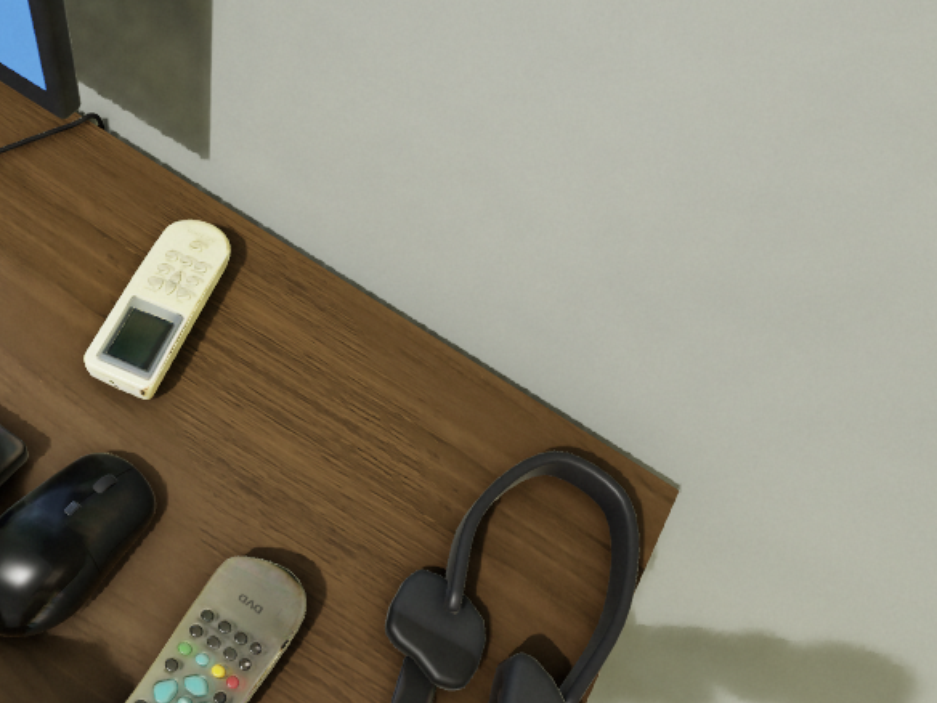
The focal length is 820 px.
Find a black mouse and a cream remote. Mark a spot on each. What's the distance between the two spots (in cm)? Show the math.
Black mouse: pixel (63, 516), depth: about 42.6 cm
Cream remote: pixel (186, 267), depth: about 52.2 cm
Gap in the image plane: about 15.3 cm
Depth gap = 52.2 - 42.6 = 9.6 cm
Total distance = sqrt(gap in the image plane^2 + depth gap^2) = sqrt(15.3^2 + 9.6^2) = 18.1 cm
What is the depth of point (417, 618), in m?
0.459
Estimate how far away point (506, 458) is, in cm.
52.9
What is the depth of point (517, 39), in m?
0.378
